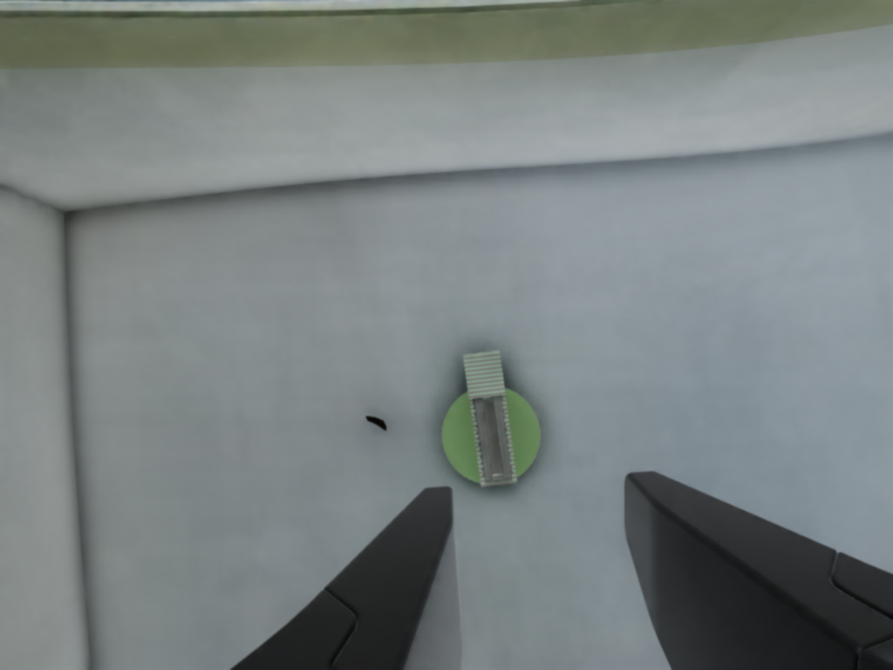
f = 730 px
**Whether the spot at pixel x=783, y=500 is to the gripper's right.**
yes

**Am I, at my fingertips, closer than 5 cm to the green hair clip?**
no

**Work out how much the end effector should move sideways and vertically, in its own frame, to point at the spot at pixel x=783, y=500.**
It's 7 cm right and 4 cm down.

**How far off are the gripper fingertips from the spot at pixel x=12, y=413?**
Approximately 13 cm.

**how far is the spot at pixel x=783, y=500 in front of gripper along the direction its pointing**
The spot at pixel x=783, y=500: 7 cm.

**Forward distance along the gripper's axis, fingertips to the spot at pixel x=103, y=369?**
10 cm along the approach axis.

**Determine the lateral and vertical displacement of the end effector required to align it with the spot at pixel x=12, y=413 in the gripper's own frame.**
It's 12 cm left and 1 cm down.

